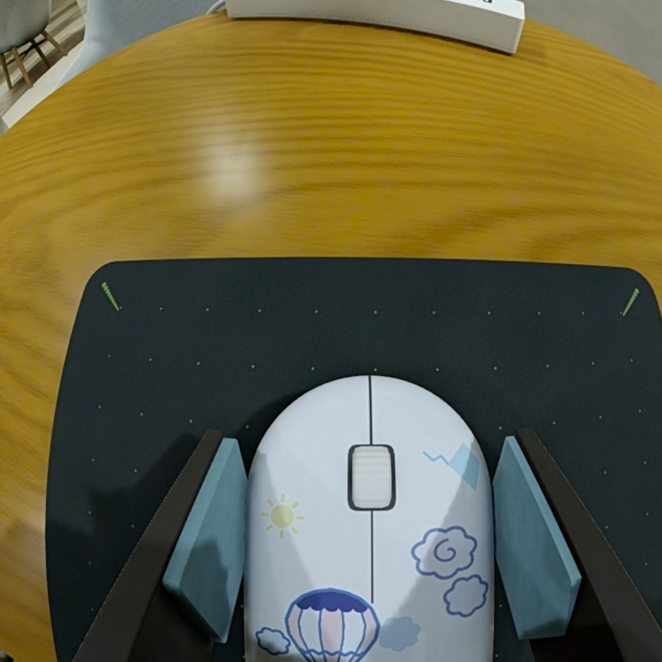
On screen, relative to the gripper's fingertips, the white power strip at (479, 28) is higher.
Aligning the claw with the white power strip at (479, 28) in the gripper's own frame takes 80 mm right and 179 mm up.
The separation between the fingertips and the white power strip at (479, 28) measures 274 mm.
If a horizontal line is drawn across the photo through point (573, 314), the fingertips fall below it.
